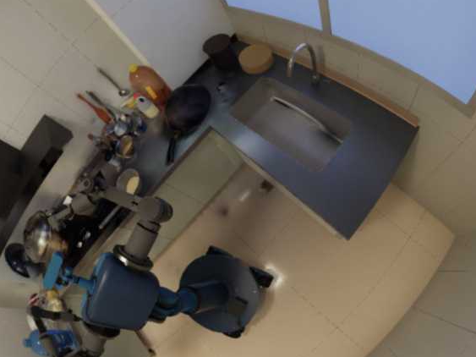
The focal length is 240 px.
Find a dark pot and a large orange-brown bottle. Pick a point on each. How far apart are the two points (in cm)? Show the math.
Dark pot: pixel (217, 48), depth ~ 133.3 cm
Large orange-brown bottle: pixel (158, 93), depth ~ 142.9 cm
Offset across the image ~ 43.9 cm
Depth offset = 142.9 - 133.3 = 9.6 cm
Straight-line distance = sqrt(offset across the image**2 + depth offset**2) = sqrt(43.9**2 + 9.6**2) = 44.9 cm
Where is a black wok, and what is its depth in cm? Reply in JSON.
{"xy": [183, 100], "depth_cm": 132.3}
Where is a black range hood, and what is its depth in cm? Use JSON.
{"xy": [4, 180], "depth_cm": 93.9}
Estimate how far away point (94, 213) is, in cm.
143.5
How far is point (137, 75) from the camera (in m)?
1.306
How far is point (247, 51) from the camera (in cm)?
138.8
